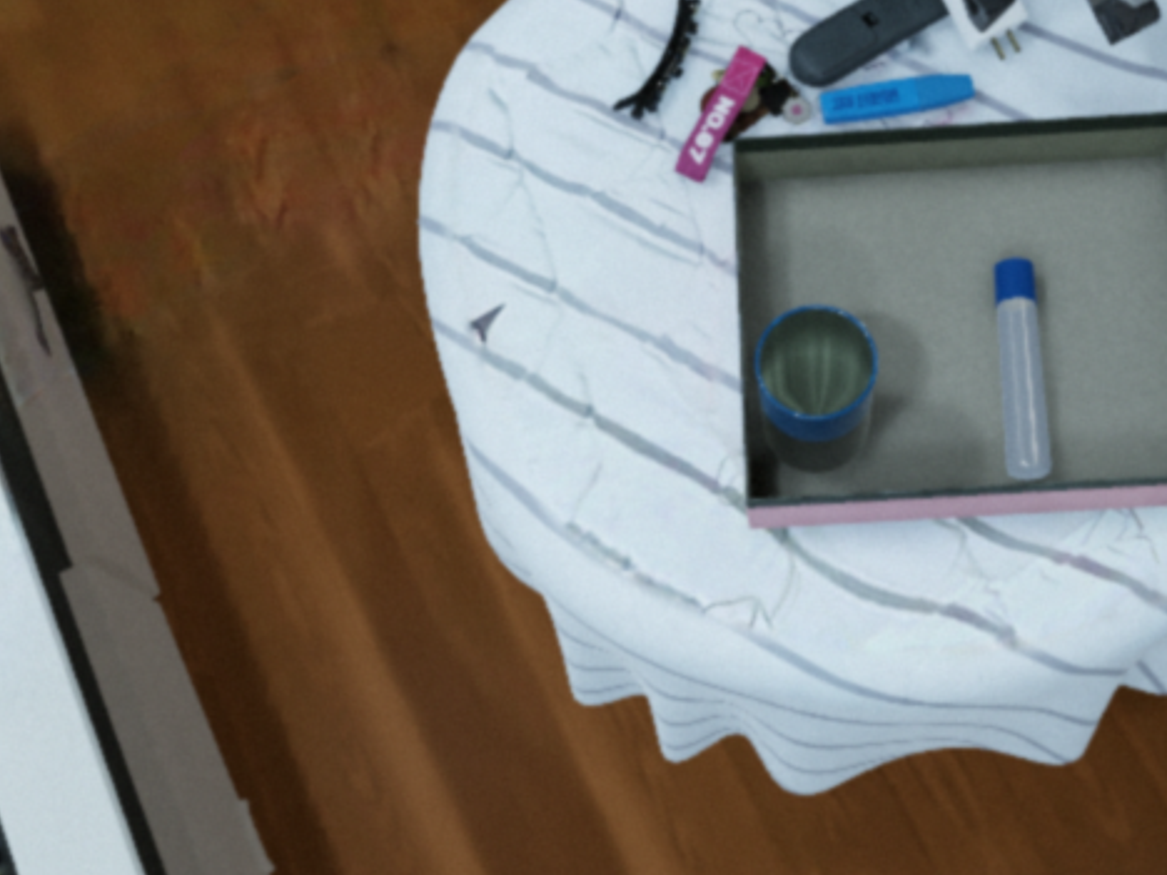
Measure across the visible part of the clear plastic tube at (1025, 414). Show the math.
True span ≈ 11.3 cm
Endpoints: (1018, 299), (1029, 478)
Span in pixels = √((1029 − 1018)² + (478 − 299)²) = 179 px
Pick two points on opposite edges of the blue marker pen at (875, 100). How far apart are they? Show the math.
True span ≈ 6.5 cm
Endpoints: (820, 110), (917, 94)
Span in pixels = √((917 − 820)² + (110 − 94)²) = 98 px
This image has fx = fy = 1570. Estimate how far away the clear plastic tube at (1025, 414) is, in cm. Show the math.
Depth = focal length × true span ÷ span in pixels = 1570 × 11.3 ÷ 179 = 99.1 cm
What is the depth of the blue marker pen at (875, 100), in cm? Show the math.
Depth = focal length × true span ÷ span in pixels = 1570 × 6.5 ÷ 98 = 104.1 cm
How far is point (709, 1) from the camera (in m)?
1.096
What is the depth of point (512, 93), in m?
1.072
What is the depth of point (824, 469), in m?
0.950
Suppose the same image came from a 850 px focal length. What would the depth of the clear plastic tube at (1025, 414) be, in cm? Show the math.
Depth = focal length × true span ÷ span in pixels = 850 × 11.3 ÷ 179 = 53.7 cm
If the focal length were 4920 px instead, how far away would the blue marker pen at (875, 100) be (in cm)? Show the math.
Depth = focal length × true span ÷ span in pixels = 4920 × 6.5 ÷ 98 = 326.3 cm
